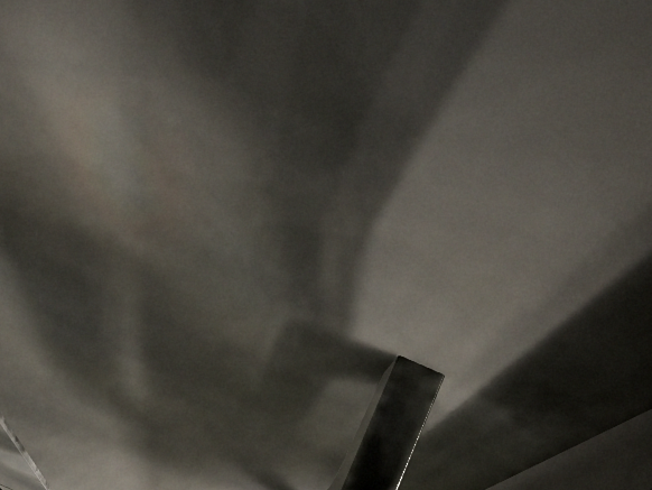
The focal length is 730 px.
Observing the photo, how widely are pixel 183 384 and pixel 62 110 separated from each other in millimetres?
120

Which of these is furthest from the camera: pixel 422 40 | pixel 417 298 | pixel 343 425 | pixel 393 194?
pixel 343 425

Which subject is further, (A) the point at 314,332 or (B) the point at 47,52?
(A) the point at 314,332

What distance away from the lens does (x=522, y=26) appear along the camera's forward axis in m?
0.079

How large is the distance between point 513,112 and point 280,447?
0.592 ft

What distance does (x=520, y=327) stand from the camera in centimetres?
12.9

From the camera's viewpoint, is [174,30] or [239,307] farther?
[239,307]

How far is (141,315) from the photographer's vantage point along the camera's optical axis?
191 millimetres

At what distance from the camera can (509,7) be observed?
78mm

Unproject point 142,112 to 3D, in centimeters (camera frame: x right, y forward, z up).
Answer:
(-3.0, 11.7, 2.1)

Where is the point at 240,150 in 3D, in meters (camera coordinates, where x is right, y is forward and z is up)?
(-0.014, 0.116, 0.015)

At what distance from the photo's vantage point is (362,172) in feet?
0.360

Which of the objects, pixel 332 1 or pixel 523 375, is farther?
pixel 523 375

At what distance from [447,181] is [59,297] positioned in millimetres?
136

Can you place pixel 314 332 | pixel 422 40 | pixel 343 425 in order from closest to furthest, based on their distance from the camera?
pixel 422 40
pixel 314 332
pixel 343 425

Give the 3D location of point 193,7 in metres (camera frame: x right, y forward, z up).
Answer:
(-0.017, 0.095, 0.031)

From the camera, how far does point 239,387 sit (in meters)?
0.209

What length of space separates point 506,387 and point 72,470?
0.368m

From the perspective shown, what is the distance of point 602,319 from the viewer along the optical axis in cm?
11.8

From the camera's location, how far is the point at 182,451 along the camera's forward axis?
0.983 feet

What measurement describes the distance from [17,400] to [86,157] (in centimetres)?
24.0

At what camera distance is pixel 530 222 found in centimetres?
10.5
